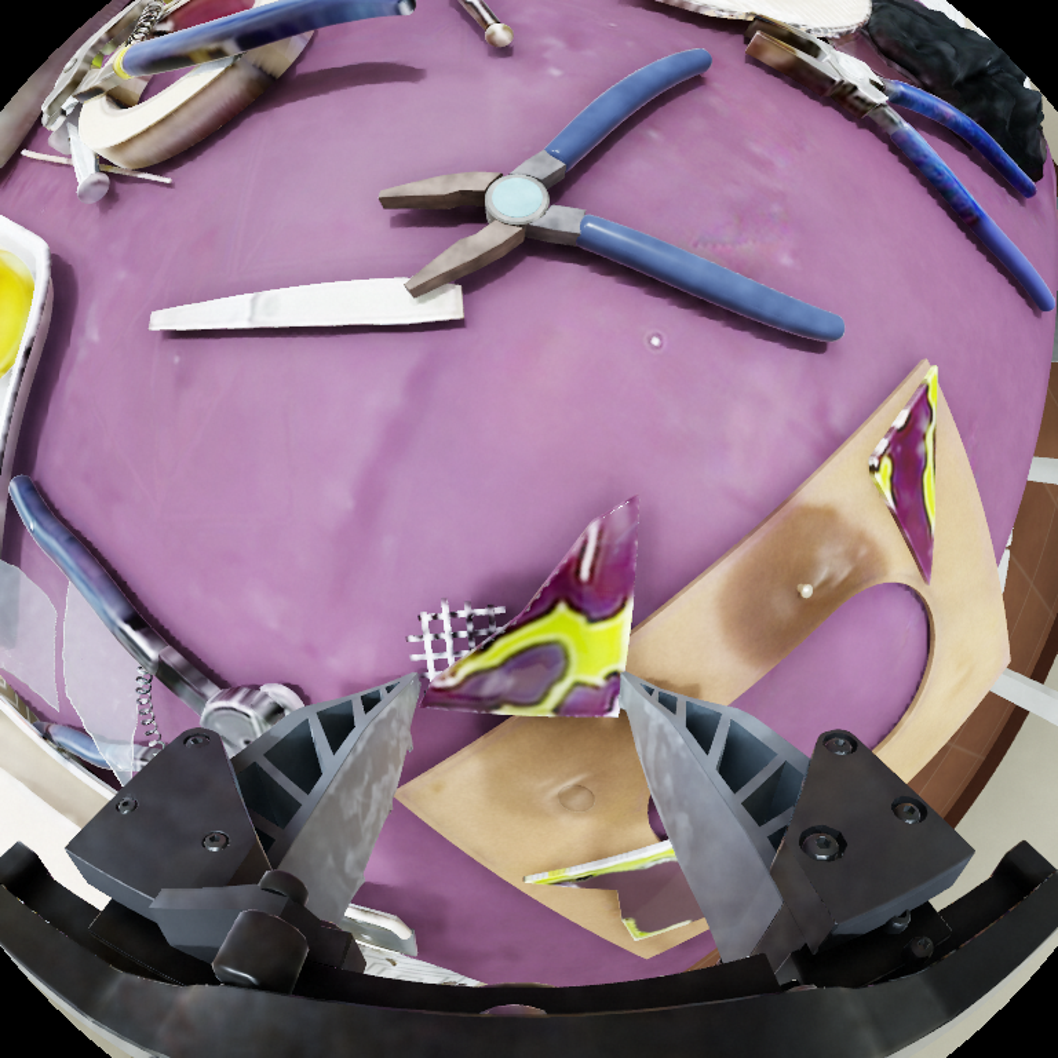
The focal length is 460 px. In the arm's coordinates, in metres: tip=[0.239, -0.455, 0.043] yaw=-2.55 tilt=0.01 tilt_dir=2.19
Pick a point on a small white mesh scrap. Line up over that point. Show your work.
Small white mesh scrap: at (469, 621)
Going straight down, the gripper lands at: (519, 677)
Offset right in the image ~ -0.014 m
Offset up in the image ~ 0.019 m
Image right, in the arm's axes = (cos(yaw), sin(yaw)) = (cos(-2.55), sin(-2.55)) = (-0.830, -0.558)
Image up, in the arm's axes = (-sin(yaw), cos(yaw)) = (0.558, -0.830)
Move = offset right * image right + offset up * image up = -0.014 * (-0.830, -0.558) + 0.019 * (0.558, -0.830) = (0.022, -0.008) m
Goal = tip + move = (0.239, -0.455) + (0.022, -0.008) = (0.261, -0.463) m
Distance to move = sqrt(0.022**2 + (-0.008)**2) = 0.023 m
Lined up to begin with (within 0.02 m)? 0.023 >= 0.02, so no
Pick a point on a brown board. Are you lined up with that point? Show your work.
Brown board: at (841, 506)
Going straight down, the gripper lands at: (519, 677)
Offset right in the image ~ 0.099 m
Offset up in the image ~ 0.052 m
Image right, in the arm's axes = (cos(yaw), sin(yaw)) = (cos(-2.55), sin(-2.55)) = (-0.830, -0.558)
Image up, in the arm's axes = (-sin(yaw), cos(yaw)) = (0.558, -0.830)
Move = offset right * image right + offset up * image up = 0.099 * (-0.830, -0.558) + 0.052 * (0.558, -0.830) = (-0.053, -0.098) m
Goal = tip + move = (0.239, -0.455) + (-0.053, -0.098) = (0.186, -0.553) m
Distance to move = sqrt((-0.053)**2 + (-0.098)**2) = 0.111 m
Lined up (within 0.02 m)? 0.111 >= 0.02, so no
